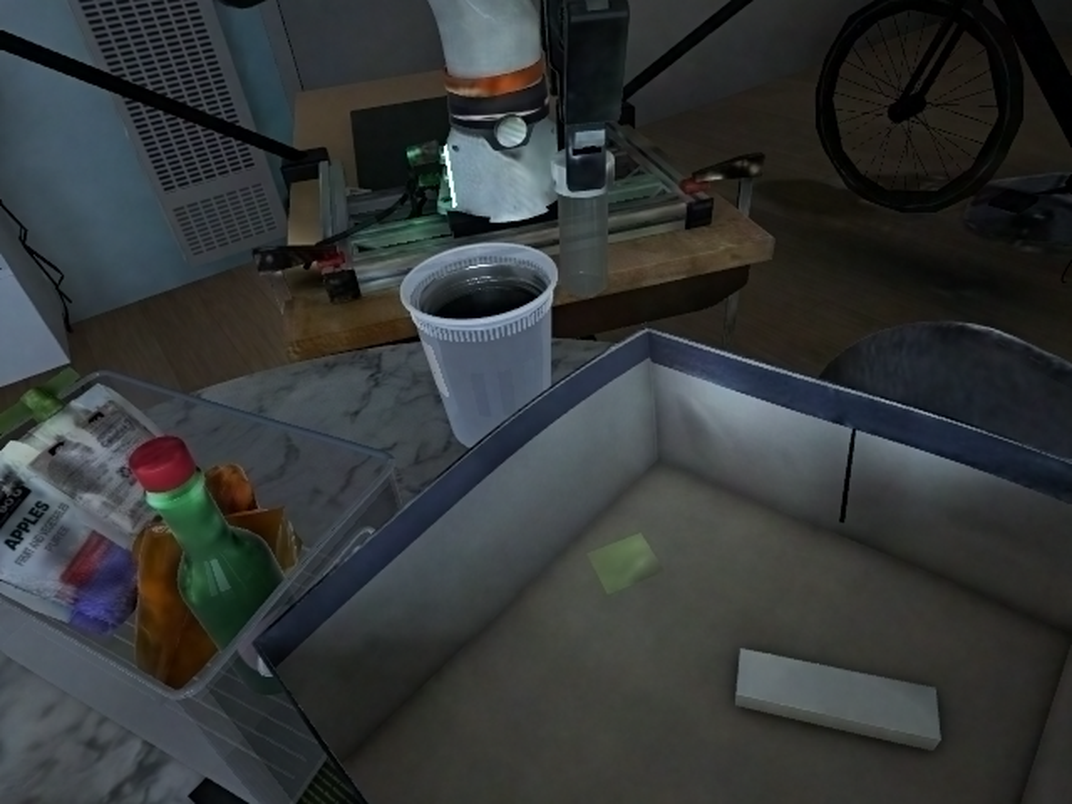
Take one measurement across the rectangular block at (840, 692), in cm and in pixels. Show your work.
Actual span ≈ 2.9 cm
Endpoints: (833, 728), (845, 670)
Span in pixels = √((845 − 833)² + (728 − 670)²) = 59 px
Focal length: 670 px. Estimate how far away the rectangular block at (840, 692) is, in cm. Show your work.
Distance = focal length × actual span / span in pixels = 670 × 2.9 / 59 = 32.9 cm
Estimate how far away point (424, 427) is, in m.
0.575
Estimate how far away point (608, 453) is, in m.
0.466
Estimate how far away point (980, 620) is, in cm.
37.0
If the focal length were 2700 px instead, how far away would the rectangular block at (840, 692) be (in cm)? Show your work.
Distance = focal length × actual span / span in pixels = 2700 × 2.9 / 59 = 132.7 cm
